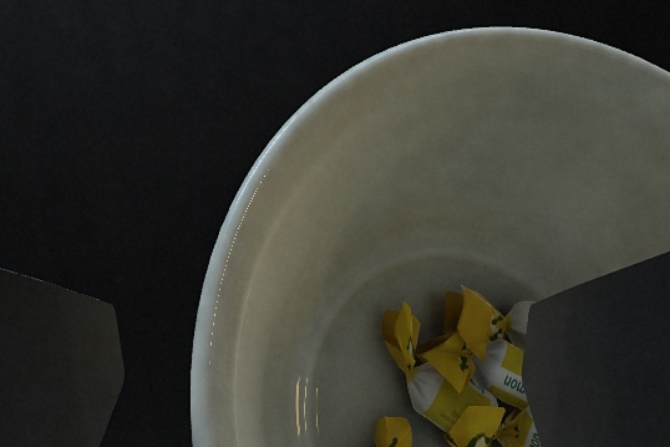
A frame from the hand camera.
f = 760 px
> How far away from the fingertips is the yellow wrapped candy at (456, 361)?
Something like 12.1 centimeters.
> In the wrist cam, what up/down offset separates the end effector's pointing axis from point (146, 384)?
Around 8.2 centimeters down, I think.
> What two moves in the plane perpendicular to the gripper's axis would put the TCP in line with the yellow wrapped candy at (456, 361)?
Move 3.2 centimeters right and 7.8 centimeters down.
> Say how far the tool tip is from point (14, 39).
I'd put it at 17.9 centimeters.
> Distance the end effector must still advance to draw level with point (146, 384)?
About 8.2 centimeters.
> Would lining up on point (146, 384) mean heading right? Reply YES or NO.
NO
